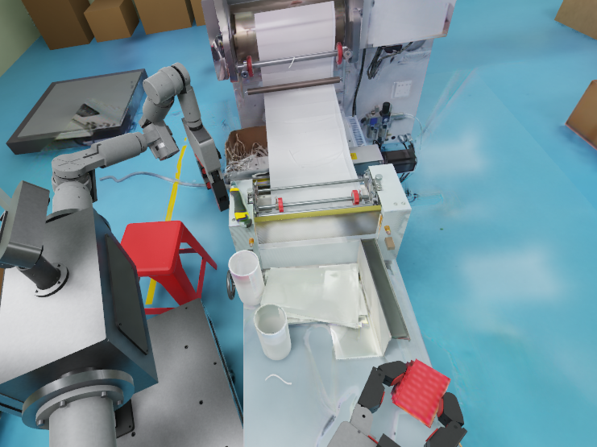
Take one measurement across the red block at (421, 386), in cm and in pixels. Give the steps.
Actual size ≈ 11.1 cm
Endpoints: (408, 413), (431, 367)
Size in pixels = √((431 − 408)² + (413 − 367)²) = 51 px
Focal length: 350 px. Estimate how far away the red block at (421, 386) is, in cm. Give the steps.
Depth = focal length × actual size / size in pixels = 350 × 11.1 / 51 = 76.2 cm
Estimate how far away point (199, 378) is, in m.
1.13
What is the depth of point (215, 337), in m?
1.35
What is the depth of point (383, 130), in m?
1.97
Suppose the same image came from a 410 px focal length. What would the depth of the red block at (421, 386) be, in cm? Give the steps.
Depth = focal length × actual size / size in pixels = 410 × 11.1 / 51 = 89.2 cm
